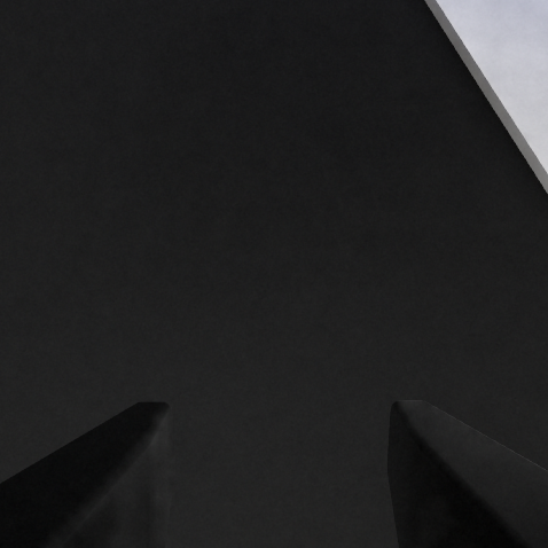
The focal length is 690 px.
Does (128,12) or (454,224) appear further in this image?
(128,12)

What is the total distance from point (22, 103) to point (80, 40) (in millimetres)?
28

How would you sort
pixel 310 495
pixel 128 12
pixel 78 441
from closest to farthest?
pixel 78 441, pixel 310 495, pixel 128 12

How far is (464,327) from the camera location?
19.4 centimetres

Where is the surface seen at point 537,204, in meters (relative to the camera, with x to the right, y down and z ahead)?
(0.078, -0.021, 0.205)

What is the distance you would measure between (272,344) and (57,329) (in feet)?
0.199

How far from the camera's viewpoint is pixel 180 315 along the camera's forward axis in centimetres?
19.5

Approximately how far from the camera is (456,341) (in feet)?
0.633

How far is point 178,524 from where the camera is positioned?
0.583ft

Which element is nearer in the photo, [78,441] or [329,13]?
[78,441]

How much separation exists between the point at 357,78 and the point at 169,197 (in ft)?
0.229

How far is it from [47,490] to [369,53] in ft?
0.630

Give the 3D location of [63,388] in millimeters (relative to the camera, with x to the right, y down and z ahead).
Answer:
(-58, 32, 188)

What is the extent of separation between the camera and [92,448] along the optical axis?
0.067 meters

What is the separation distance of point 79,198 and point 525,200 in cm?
13.3

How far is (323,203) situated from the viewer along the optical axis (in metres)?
0.205

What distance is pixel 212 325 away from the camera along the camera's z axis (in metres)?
0.194

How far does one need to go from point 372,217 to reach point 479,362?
0.171 ft

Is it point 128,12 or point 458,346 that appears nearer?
point 458,346

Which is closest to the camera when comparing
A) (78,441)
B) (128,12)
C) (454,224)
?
(78,441)

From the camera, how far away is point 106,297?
19.6 cm

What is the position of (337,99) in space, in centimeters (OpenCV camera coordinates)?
(2.0, -5.4, 21.6)

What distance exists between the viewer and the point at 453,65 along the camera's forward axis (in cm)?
21.9
